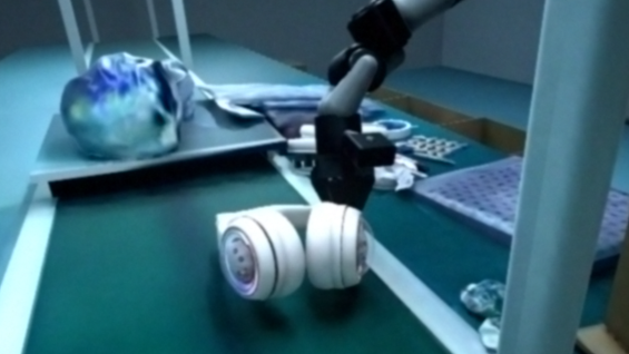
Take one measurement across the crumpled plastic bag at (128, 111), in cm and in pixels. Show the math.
Physical size: about 18.7 cm
Opposite edges: (128, 53), (128, 158)
Size in pixels = 158 - 53 = 105 px
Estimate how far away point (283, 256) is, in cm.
45.3
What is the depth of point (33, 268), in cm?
60.6
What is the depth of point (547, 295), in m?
0.312
